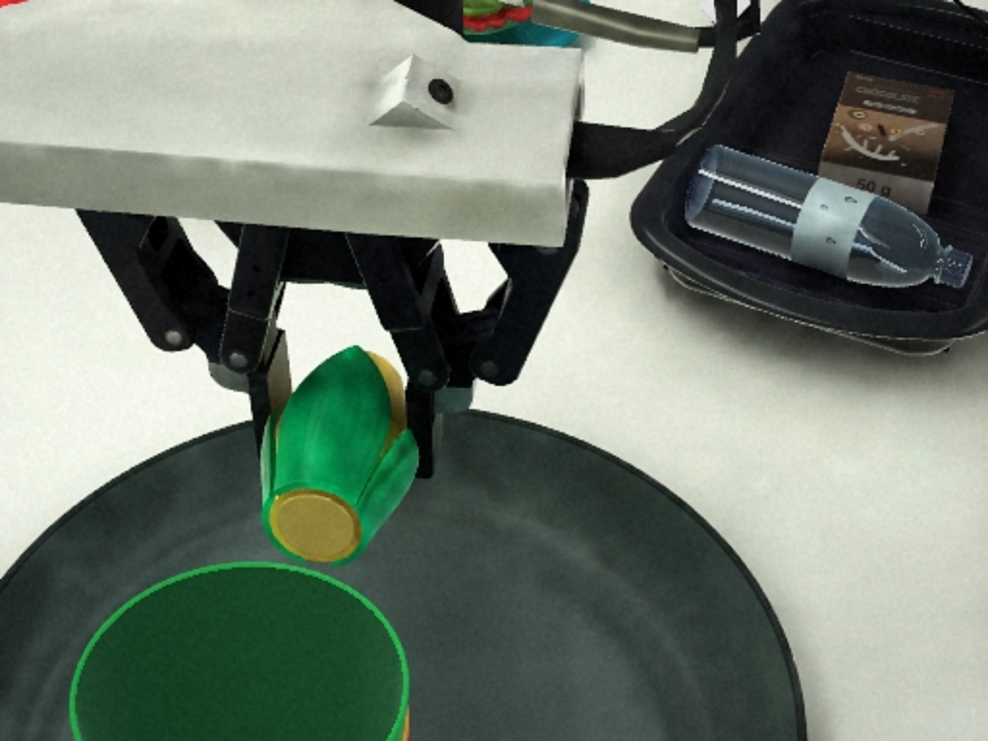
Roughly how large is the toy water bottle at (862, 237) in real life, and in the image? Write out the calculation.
Actual size: about 11.7 cm
Edge pixels: (690, 180), (968, 272)
Size in the image = sqrt((968 - 690)^2 + (272 - 180)^2) = 293 px
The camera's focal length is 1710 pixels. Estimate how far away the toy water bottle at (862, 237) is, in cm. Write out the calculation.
Depth = focal length * actual size / size in the image = 1710 * 11.7 / 293 = 68.3 cm
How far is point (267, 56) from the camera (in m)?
0.345
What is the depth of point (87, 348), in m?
0.666
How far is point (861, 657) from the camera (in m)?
0.558
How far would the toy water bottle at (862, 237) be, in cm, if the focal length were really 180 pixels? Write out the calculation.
Depth = focal length * actual size / size in the image = 180 * 11.7 / 293 = 7.2 cm
